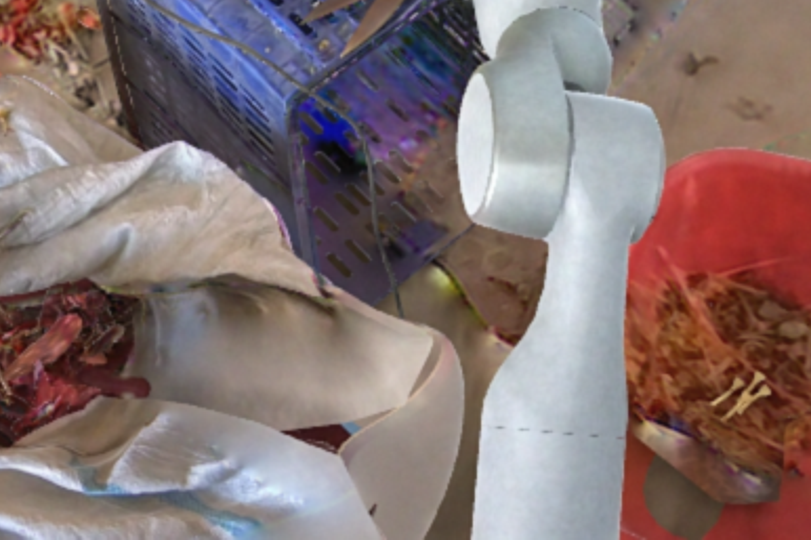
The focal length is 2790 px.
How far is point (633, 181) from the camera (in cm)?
166.3
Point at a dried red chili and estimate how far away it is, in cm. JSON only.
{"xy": [61, 333], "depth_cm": 219.9}
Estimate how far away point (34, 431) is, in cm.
214.8
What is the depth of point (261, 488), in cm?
209.1
